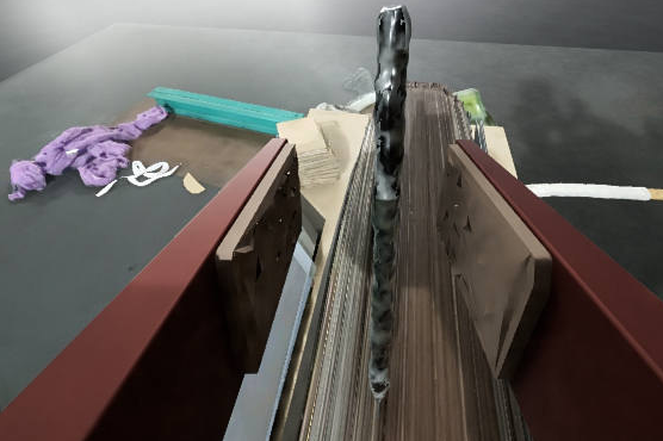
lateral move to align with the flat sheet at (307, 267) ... left: 5 centimeters
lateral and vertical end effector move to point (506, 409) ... right: 6 centimeters; down: 11 centimeters
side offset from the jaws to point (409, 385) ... right: 2 centimeters
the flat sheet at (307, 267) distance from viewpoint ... 27 centimeters
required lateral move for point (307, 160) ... left
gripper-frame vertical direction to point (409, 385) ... down
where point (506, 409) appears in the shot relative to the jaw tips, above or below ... below
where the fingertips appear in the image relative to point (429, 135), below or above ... below
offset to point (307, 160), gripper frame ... left: 6 centimeters; down: 9 centimeters; forward: 23 centimeters
